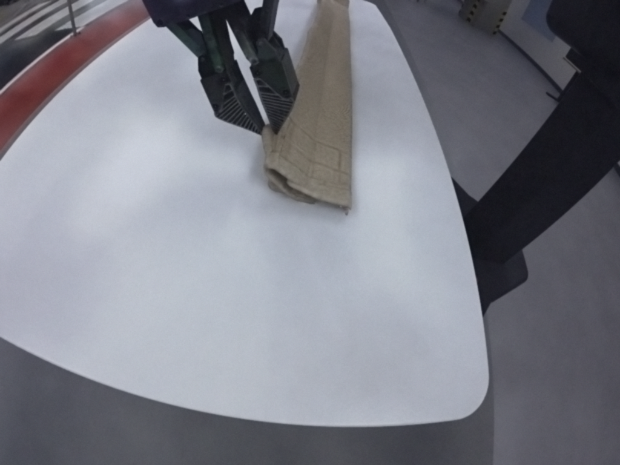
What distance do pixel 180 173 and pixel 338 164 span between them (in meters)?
0.16

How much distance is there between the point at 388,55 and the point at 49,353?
704 millimetres

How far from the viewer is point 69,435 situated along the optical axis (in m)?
0.61

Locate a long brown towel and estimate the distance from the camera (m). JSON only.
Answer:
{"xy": [318, 109], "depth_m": 0.333}

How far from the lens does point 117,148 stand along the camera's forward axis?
275 mm

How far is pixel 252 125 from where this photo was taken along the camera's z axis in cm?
24.6

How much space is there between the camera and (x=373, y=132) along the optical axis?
0.36 metres

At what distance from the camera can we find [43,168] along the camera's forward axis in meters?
0.24

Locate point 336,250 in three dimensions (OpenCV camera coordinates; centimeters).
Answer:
(2.3, 1.5, 25.8)

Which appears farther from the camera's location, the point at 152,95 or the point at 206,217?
the point at 152,95

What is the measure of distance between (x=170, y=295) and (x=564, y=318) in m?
1.88

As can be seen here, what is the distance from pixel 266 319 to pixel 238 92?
17.7 cm

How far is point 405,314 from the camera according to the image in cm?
23.6

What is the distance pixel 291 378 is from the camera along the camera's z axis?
0.19m

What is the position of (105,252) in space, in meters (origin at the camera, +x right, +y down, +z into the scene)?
(-0.173, 0.017, 0.212)

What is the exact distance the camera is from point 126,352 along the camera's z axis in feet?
0.58

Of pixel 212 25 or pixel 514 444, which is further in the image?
pixel 514 444

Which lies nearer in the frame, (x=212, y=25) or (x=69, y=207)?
(x=212, y=25)
